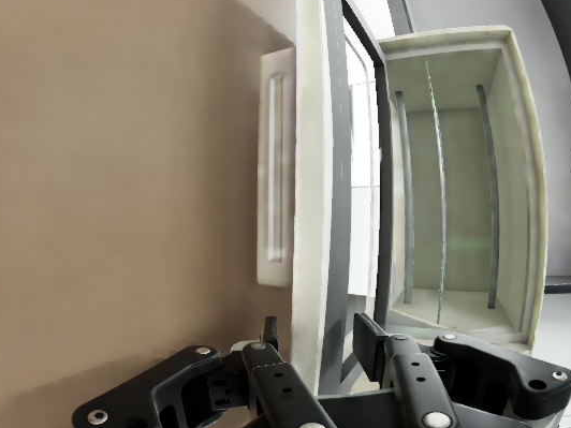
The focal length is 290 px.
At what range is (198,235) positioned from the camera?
0.474 ft

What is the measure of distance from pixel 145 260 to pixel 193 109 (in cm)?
8.0

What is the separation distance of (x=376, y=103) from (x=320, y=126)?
0.554 feet

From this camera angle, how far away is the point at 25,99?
0.070 meters

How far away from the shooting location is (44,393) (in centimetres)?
6.8

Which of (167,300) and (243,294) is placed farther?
(243,294)

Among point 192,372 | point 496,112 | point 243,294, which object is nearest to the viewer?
point 192,372

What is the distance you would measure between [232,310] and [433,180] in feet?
1.135

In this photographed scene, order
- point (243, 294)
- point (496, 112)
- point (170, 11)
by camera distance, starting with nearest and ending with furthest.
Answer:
point (170, 11), point (243, 294), point (496, 112)

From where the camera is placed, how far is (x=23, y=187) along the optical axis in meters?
0.072

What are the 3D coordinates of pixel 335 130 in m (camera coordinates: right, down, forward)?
(0.024, -0.041, 0.137)

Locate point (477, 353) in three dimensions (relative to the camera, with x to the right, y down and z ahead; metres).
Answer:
(0.066, 0.046, 0.076)

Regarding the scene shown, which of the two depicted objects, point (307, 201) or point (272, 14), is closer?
point (307, 201)

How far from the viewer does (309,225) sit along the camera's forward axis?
0.127 m

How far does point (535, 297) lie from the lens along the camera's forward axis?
18.6 centimetres

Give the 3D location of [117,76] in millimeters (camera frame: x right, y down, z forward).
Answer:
(-72, -61, 103)

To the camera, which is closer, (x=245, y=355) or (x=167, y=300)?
(x=245, y=355)

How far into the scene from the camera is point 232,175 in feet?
0.549

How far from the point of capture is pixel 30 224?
0.075 metres

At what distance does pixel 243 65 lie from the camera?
0.175 m

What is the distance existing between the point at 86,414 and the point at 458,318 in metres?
0.320

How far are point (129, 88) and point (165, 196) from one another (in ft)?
0.176

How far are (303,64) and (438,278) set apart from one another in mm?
365
